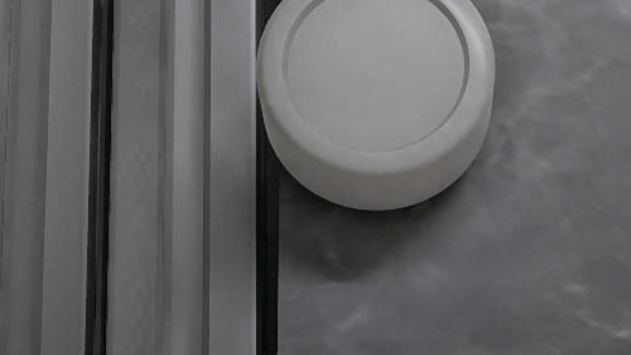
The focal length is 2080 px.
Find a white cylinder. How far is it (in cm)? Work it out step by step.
Position in the image: (395, 92)
Endpoints: (257, 84), (494, 84)
Size in the image = 494 - 257 = 237 px
Actual size ≈ 4.5 cm
Depth = focal length × actual size / size in the image = 2080 × 4.5 / 237 = 39.5 cm
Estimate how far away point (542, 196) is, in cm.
41.7
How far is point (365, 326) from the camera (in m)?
0.405
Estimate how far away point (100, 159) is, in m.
0.481
